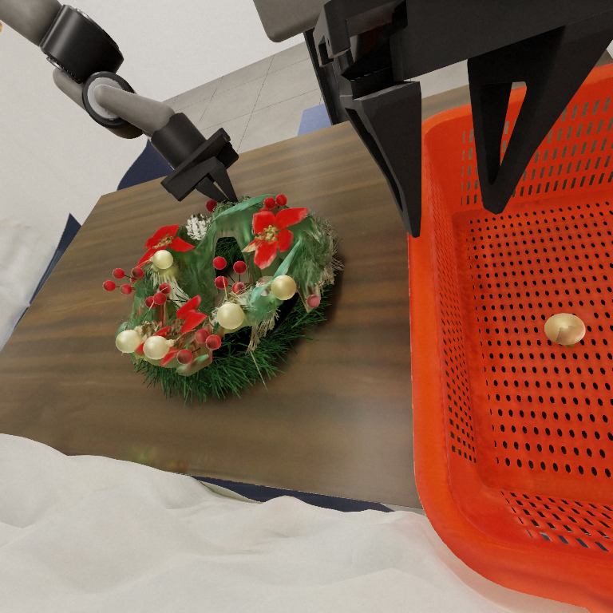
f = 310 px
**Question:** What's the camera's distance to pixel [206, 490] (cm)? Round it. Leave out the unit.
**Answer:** 30

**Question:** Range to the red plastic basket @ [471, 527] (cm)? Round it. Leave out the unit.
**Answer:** 14

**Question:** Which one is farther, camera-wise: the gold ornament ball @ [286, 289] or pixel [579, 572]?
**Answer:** gold ornament ball @ [286, 289]

